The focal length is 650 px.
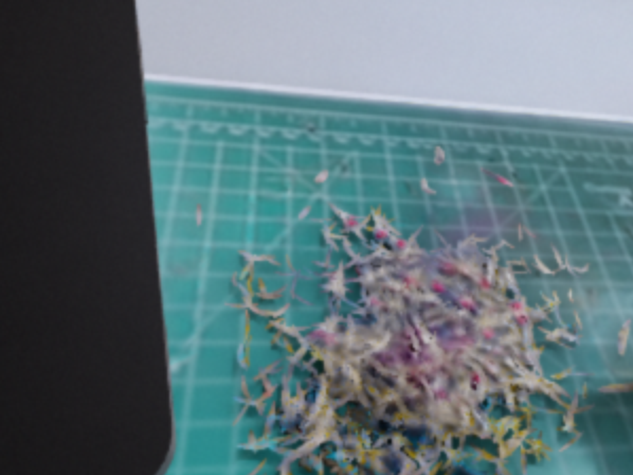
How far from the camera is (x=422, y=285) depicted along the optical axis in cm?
21.1

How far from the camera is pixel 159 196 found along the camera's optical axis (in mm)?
236

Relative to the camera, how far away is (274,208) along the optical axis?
23.5cm

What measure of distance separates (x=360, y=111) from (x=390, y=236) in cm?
7.6

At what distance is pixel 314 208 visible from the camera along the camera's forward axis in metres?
0.237

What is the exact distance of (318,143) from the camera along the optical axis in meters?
0.262

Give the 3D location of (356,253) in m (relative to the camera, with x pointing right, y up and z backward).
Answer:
(0.015, -0.005, -0.224)

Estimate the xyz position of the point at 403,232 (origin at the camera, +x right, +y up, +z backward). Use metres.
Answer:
(0.032, 0.002, -0.232)

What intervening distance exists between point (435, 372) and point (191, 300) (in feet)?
0.250

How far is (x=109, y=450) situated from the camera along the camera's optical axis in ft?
0.215

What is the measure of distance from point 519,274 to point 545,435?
0.200 feet

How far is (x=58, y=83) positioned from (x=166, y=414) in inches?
1.50

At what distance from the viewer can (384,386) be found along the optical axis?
184mm

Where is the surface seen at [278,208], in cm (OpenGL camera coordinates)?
(-1.2, 1.0, -23.6)

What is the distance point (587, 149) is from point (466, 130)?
0.182 ft

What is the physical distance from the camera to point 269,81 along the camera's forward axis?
0.956 ft

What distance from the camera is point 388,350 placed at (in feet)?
0.633
